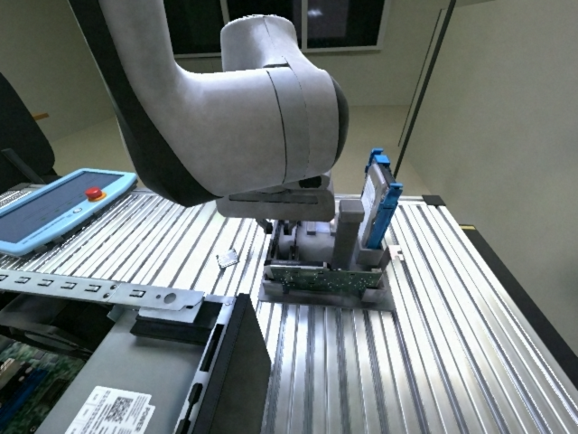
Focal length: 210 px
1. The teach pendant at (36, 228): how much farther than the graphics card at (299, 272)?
6.4 inches
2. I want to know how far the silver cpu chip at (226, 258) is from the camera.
15.4 inches
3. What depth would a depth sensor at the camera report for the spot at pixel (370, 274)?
10.4 inches
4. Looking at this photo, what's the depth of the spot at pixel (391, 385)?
9.7 inches
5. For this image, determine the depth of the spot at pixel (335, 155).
6.8 inches
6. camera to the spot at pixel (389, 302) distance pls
12.3 inches
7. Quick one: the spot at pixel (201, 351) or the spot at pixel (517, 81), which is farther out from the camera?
the spot at pixel (517, 81)
